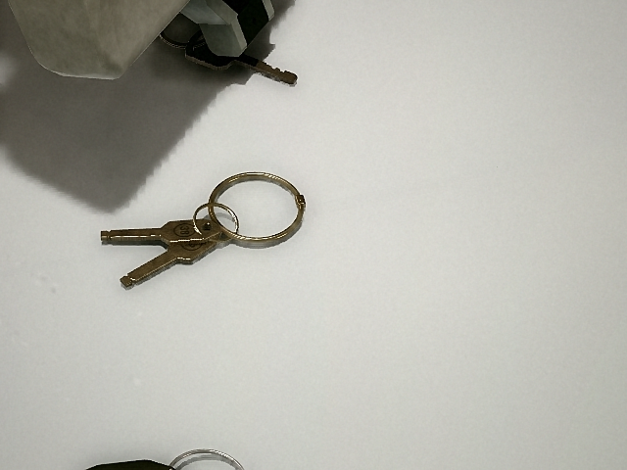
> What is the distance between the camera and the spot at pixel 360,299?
about 90.7cm
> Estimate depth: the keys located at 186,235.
about 92.1cm
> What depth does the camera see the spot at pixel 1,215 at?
about 93.2cm
